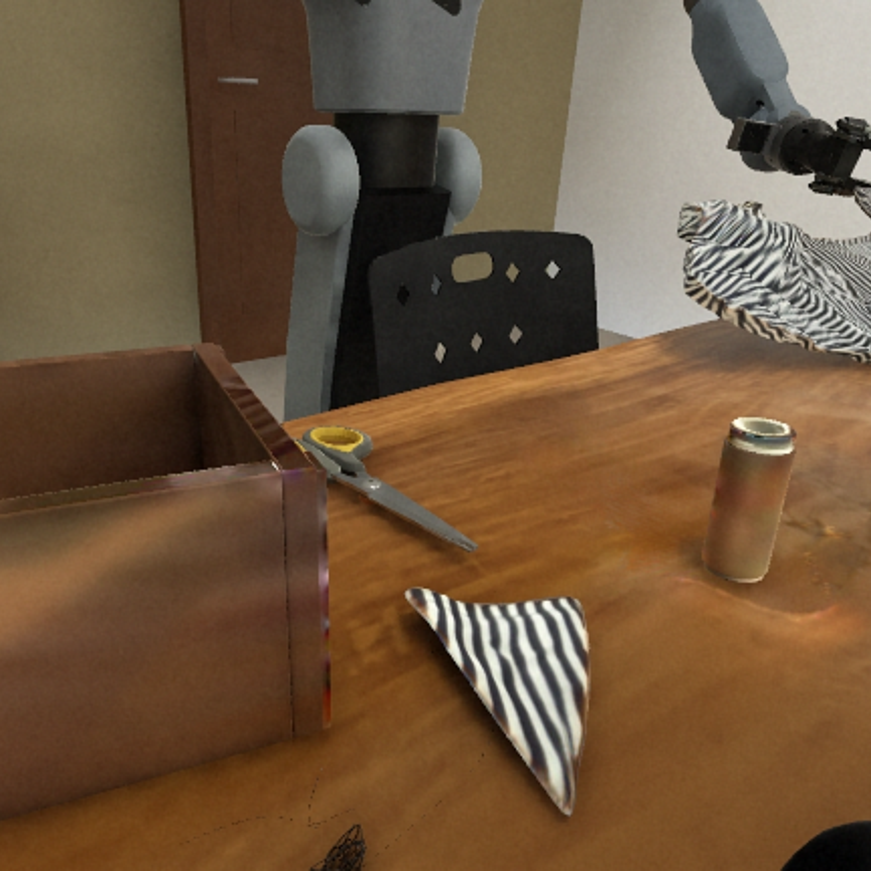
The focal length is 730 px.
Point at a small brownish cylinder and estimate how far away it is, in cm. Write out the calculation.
Position in the image: (742, 541)
Endpoints: (730, 580), (766, 419)
Apparent span = √((766 − 730)² + (580 − 419)²) = 165 px
Actual span ≈ 6.1 cm
Depth = focal length × actual span ÷ apparent span = 730 × 6.1 ÷ 165 = 27.0 cm
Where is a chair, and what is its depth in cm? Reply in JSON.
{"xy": [408, 365], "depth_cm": 93.9}
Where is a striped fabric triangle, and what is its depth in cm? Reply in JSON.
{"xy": [539, 638], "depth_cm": 23.8}
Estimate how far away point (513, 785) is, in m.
0.19
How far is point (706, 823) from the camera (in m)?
0.18
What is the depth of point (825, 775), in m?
0.19
